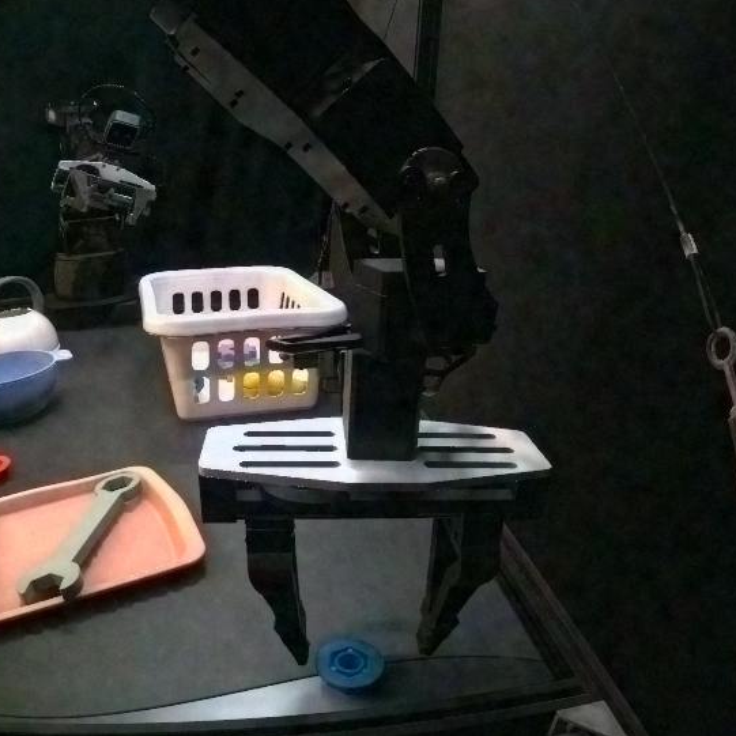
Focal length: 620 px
**how far apart the blue disc seen at (x=346, y=657) and the spot at pixel (x=134, y=373)**
543mm

**Range to the white basket seen at (x=177, y=333)?**
538mm

**State how much farther from the camera the toy wrench seen at (x=72, y=558) is than the blue disc seen at (x=346, y=657).**
48mm

**Looking at this photo, what's the depth of the spot at pixel (x=376, y=610)?**
351mm

**Check: the spot at pixel (x=134, y=373) nearer than 900mm to camera? (Y/N)**
Y

**Say how much deeper the spot at pixel (x=611, y=642) sits than the spot at pixel (x=391, y=146).**
98mm

**Which sits further from the lens, the spot at pixel (x=475, y=215) or the spot at pixel (x=246, y=612)?**
the spot at pixel (x=475, y=215)

